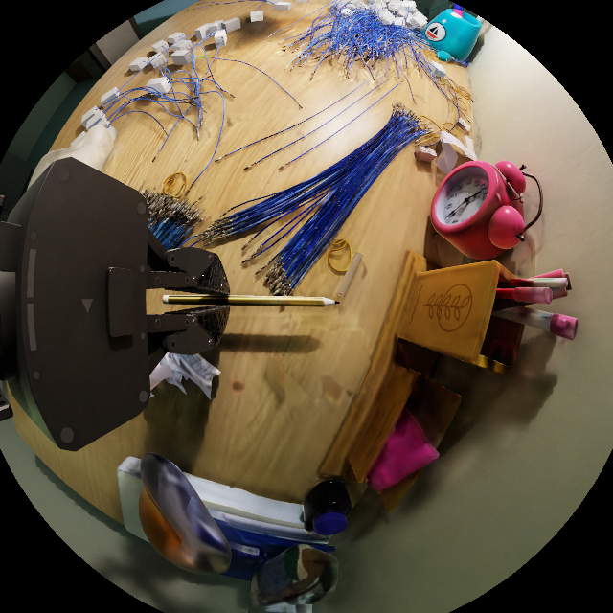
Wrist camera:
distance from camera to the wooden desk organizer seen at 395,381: 0.215 metres
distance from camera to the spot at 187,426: 0.220 metres
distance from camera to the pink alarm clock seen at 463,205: 0.186 metres
